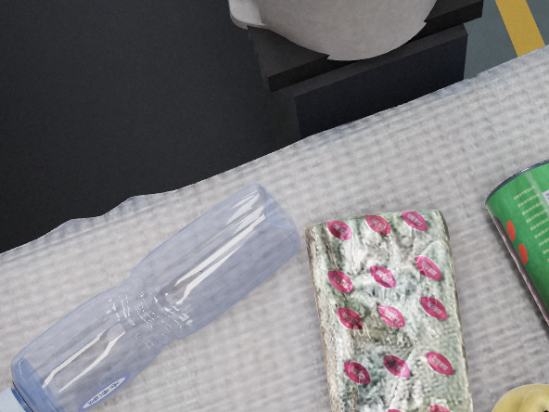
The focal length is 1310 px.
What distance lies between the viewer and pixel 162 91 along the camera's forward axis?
5.344 ft

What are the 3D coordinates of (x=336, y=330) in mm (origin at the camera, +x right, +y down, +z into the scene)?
(42, 85, 892)

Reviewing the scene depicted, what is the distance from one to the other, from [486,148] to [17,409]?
378mm

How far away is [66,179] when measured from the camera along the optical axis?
1598 millimetres

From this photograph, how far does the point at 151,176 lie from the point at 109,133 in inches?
3.18

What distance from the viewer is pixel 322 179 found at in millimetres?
951

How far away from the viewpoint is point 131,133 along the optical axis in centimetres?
161.2

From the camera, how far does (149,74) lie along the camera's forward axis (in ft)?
5.377

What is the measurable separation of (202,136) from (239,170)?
647 mm

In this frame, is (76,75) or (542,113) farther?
(76,75)

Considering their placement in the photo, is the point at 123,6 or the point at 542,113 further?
the point at 123,6

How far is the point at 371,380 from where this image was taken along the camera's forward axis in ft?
2.870

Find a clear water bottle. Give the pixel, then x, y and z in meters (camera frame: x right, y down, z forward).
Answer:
[258,248], at (-0.011, 0.028, 0.879)

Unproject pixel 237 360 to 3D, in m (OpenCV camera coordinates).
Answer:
(-0.025, 0.107, 0.909)

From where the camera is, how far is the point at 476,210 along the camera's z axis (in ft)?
3.062

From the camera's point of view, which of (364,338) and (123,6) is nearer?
(364,338)

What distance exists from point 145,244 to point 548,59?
328 millimetres

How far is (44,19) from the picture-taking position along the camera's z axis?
168.1cm
